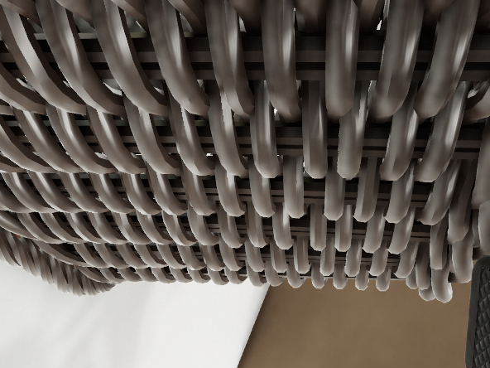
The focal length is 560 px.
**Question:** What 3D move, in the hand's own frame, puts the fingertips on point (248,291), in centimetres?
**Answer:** 2.8 cm right, 12.4 cm down, 35.4 cm forward

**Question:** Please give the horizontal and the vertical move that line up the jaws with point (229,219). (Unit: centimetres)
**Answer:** 0.9 cm right, 1.3 cm up

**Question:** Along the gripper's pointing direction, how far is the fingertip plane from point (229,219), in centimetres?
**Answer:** around 2.0 cm

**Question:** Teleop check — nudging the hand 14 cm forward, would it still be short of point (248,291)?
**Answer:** yes

